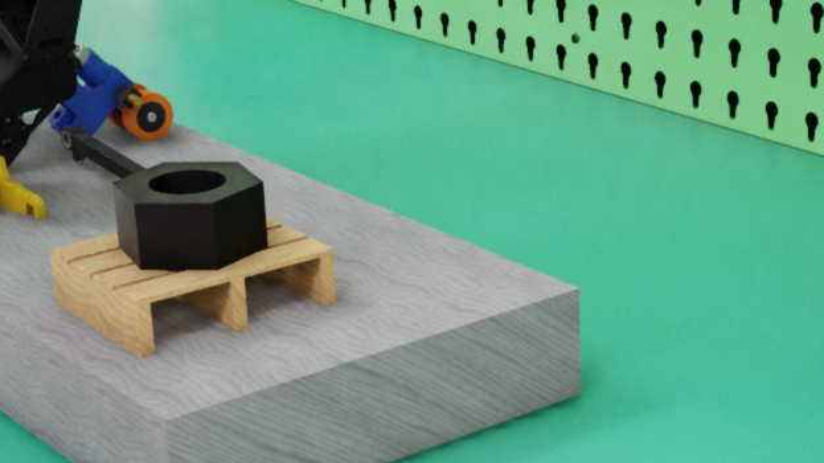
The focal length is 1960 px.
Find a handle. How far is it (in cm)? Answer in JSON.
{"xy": [117, 163], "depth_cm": 150.1}
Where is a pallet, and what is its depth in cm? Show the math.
Location: (93, 281)
Endpoints: (57, 303), (334, 272)
Size in pixels = sqrt((334 - 57)**2 + (303 - 272)**2) = 279 px
Physical size ~ 18.2 cm
Distance from the camera = focal length * physical size / size in pixels = 1960 * 18.2 / 279 = 127.9 cm
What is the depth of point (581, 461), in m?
1.22
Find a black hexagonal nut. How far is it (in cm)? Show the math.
Location: (156, 218)
Endpoints: (115, 215), (265, 215)
Size in pixels = 265 - 115 = 150 px
Physical size ~ 9.6 cm
Distance from the camera = focal length * physical size / size in pixels = 1960 * 9.6 / 150 = 125.4 cm
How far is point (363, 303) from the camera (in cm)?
126.6
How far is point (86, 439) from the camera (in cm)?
121.1
